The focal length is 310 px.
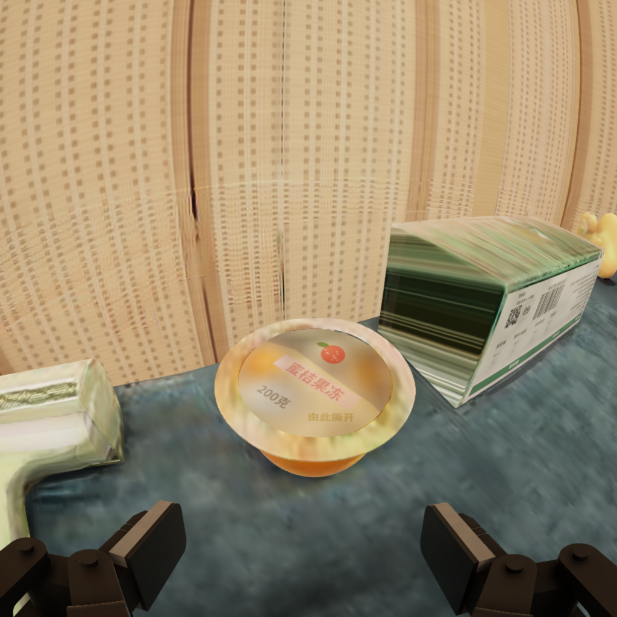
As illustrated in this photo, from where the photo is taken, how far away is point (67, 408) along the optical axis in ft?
0.38

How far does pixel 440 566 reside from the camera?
6.6cm

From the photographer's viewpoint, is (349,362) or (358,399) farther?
(349,362)

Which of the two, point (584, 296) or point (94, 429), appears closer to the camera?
point (94, 429)

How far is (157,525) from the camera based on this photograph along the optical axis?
6.9 cm

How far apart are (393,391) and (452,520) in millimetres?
64

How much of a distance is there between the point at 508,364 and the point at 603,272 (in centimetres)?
43.2

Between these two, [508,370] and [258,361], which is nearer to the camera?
[258,361]

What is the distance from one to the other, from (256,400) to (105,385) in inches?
4.14

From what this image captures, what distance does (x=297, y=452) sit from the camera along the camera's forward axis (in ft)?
0.34

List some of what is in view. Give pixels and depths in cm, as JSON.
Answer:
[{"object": "orange jelly cup", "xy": [282, 407], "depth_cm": 12.3}]

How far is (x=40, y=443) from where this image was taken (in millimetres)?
108

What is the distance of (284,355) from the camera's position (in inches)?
5.92

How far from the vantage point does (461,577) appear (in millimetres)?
53

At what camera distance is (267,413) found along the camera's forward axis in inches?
4.72

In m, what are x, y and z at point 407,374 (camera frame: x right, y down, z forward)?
(0.046, 0.031, 0.139)

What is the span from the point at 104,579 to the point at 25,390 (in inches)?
5.26

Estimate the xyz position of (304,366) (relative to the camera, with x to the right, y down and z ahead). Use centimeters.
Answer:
(-0.2, 2.7, 14.4)
